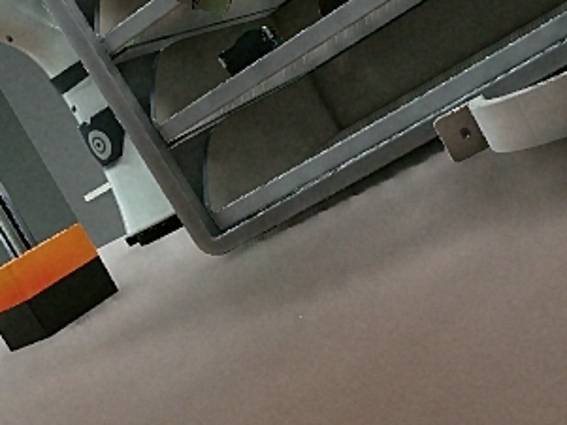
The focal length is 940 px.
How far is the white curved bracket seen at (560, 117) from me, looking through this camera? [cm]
39.0 centimetres
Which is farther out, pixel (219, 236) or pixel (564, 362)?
pixel (219, 236)
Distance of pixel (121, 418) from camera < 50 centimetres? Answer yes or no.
yes
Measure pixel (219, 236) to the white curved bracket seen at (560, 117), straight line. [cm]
27.0 centimetres
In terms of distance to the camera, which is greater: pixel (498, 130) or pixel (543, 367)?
pixel (498, 130)
